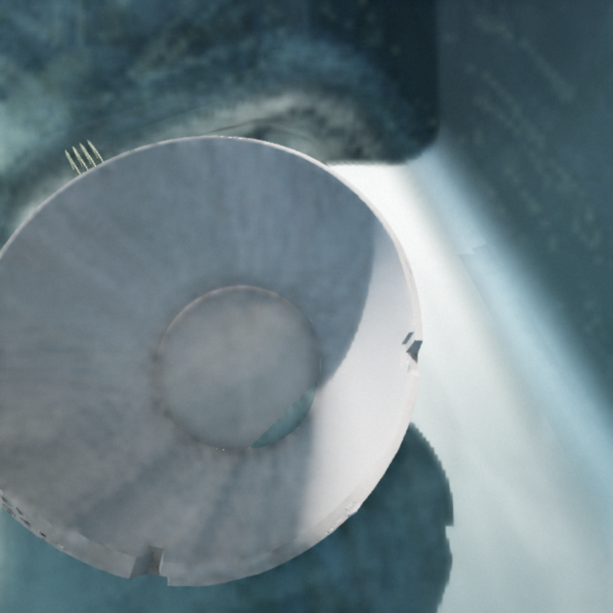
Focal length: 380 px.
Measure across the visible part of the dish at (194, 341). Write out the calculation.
Real size ≈ 16.1 cm
Edges: (211, 136), (211, 585)
Size in the image = 585 − 136 = 449 px
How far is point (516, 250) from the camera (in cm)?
18.0
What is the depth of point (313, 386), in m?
0.199
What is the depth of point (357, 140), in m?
0.273
